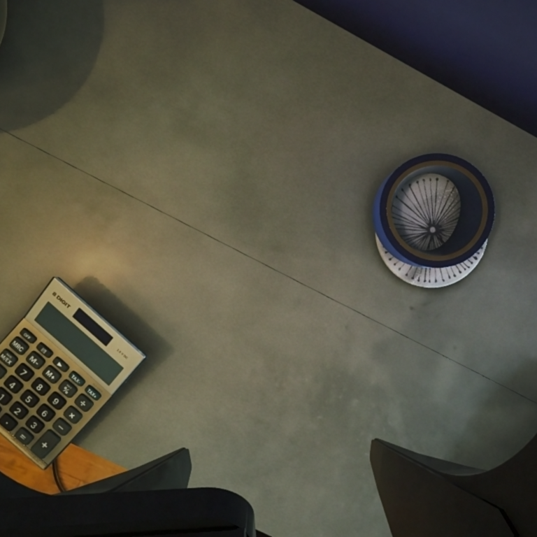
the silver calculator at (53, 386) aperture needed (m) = 0.100
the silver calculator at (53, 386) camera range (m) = 0.305
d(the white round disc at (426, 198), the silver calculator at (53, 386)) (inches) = 14.3
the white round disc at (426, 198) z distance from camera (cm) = 32.7
